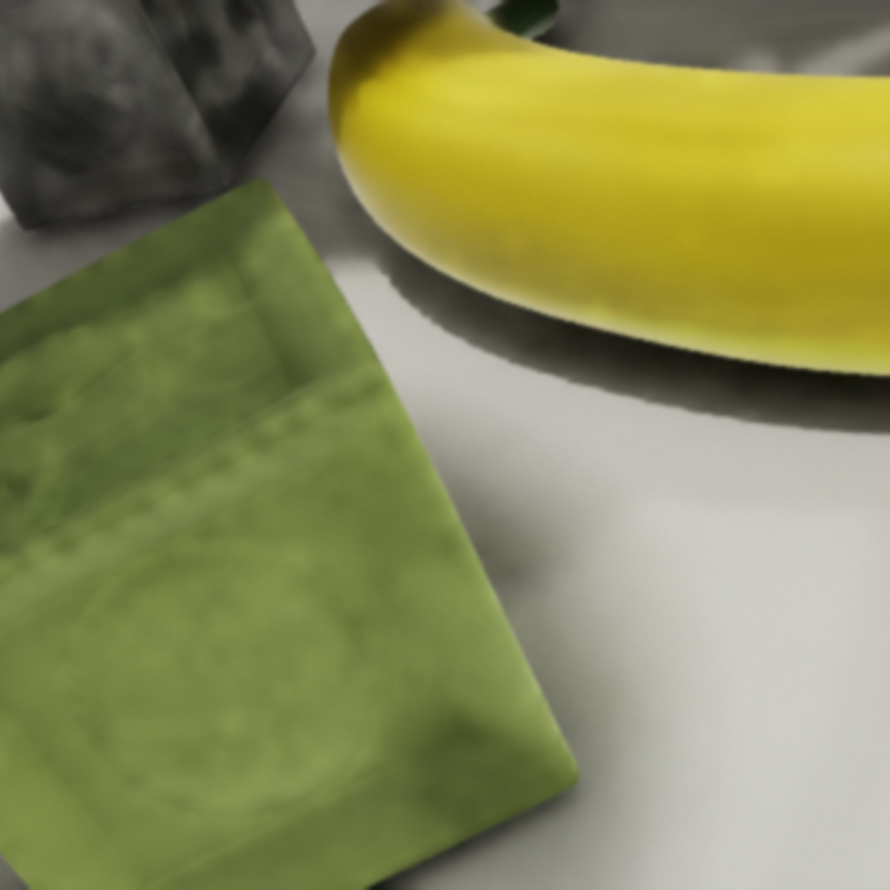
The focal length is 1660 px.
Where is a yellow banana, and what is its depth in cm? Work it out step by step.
Position in the image: (799, 171)
Endpoints: (659, 343), (705, 69)
Span in pixels = sqrt((705 - 659)**2 + (343 - 69)**2) = 278 px
Physical span ~ 3.3 cm
Depth = focal length * physical span / span in pixels = 1660 * 3.3 / 278 = 19.7 cm
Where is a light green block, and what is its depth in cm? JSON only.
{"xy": [166, 530], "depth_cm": 14.7}
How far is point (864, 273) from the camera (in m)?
0.176
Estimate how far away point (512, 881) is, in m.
0.162
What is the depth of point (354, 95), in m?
0.252
